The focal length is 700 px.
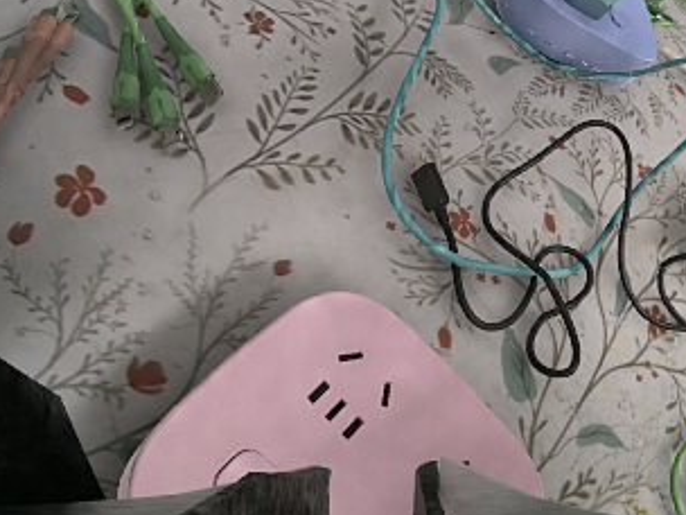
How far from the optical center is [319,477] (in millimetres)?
65

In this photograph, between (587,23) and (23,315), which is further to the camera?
(587,23)

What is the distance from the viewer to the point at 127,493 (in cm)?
14.7

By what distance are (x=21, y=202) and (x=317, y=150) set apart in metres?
0.108

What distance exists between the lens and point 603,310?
0.283 meters

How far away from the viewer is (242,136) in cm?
24.3

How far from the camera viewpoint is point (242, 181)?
235mm

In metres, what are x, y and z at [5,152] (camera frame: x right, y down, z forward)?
(-0.106, -0.031, 0.200)

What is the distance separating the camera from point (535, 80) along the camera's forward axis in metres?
0.337

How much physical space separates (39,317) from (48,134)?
2.41 inches

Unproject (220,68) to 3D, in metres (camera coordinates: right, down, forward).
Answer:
(-0.047, -0.069, 0.252)

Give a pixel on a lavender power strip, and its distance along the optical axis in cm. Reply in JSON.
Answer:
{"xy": [617, 37], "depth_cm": 33.6}

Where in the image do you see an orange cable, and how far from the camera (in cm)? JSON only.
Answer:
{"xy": [16, 64], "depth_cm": 20.0}

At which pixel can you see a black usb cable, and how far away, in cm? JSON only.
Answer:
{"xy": [684, 326], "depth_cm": 29.5}

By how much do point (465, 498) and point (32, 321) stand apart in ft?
0.548

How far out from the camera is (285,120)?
25.4 centimetres

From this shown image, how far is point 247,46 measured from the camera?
262mm

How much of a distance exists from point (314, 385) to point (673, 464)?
165mm
